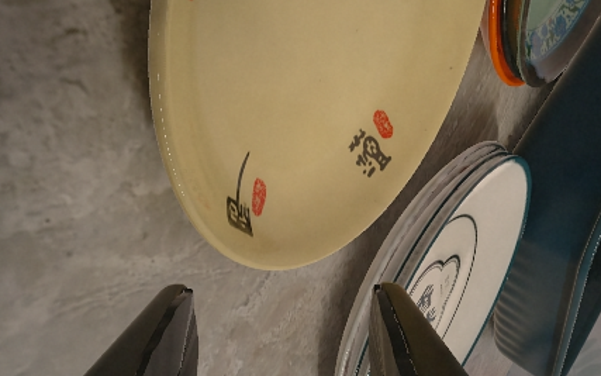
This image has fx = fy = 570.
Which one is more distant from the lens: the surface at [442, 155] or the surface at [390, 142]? The surface at [442, 155].
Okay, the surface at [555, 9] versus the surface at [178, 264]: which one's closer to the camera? The surface at [178, 264].
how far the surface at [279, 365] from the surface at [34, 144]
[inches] 6.1 in.
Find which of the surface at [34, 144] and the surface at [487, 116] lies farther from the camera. The surface at [487, 116].
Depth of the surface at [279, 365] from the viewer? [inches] 9.4 in.
